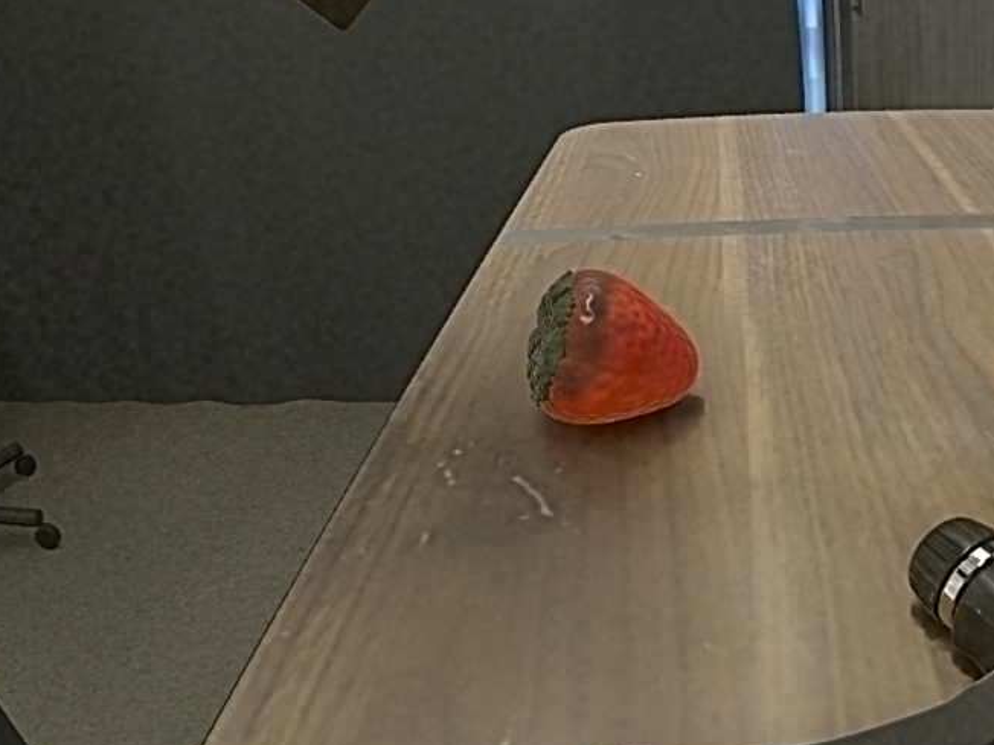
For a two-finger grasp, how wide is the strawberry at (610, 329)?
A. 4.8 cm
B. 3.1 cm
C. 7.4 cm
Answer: A
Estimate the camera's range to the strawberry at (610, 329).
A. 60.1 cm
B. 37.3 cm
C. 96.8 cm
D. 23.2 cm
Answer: D
